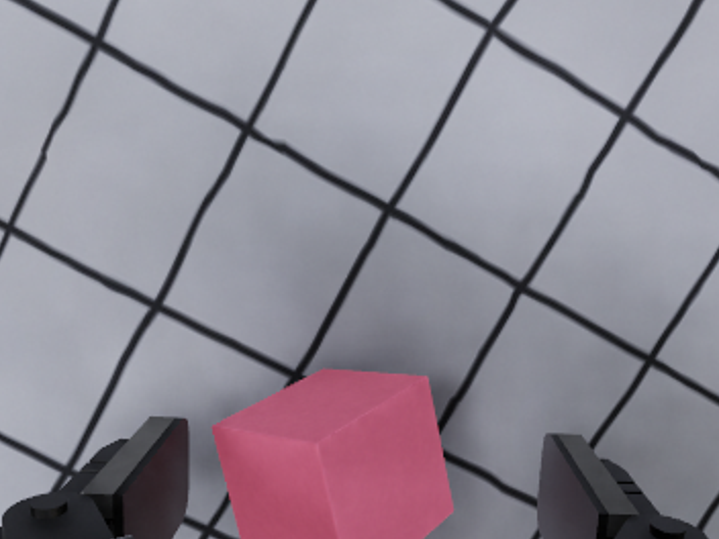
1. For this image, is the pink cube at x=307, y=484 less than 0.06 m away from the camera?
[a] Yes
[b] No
[b]
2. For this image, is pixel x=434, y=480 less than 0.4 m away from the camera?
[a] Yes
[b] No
[a]
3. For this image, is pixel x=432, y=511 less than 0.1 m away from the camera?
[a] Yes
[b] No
[b]
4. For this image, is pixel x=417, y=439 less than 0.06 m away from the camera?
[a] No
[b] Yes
[a]
